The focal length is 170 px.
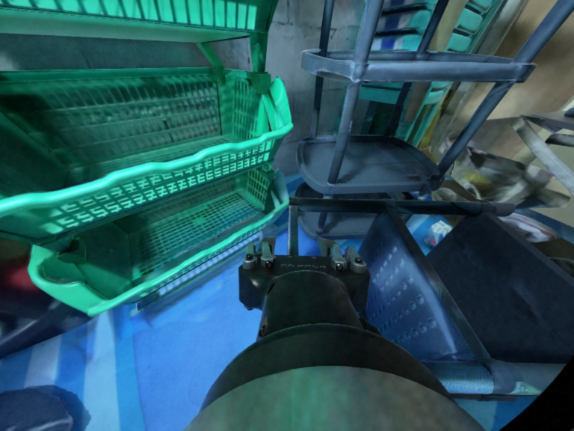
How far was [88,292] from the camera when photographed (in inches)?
12.71

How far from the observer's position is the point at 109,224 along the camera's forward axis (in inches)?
20.39

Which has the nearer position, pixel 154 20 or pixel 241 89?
pixel 154 20

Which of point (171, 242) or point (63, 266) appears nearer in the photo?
point (63, 266)

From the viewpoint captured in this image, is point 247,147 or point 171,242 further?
point 171,242

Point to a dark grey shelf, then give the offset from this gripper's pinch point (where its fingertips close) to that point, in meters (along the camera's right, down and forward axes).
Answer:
[375, 172], offset (0.264, -0.166, 0.297)

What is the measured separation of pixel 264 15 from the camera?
11.21 inches

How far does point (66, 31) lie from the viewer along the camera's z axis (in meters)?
0.280

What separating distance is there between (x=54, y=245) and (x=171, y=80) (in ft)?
1.545

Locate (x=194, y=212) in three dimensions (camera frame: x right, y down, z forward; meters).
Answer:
(-0.364, -0.010, 0.671)

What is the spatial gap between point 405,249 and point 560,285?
0.193 m

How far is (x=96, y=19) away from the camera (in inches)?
7.97

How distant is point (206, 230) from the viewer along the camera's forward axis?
0.602 metres

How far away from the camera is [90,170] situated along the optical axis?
42.4 cm

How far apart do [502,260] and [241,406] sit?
476 mm

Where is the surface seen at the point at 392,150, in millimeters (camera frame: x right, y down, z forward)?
(393, -245, 637)

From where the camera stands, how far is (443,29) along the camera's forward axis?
512mm

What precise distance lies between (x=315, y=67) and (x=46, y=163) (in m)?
0.596
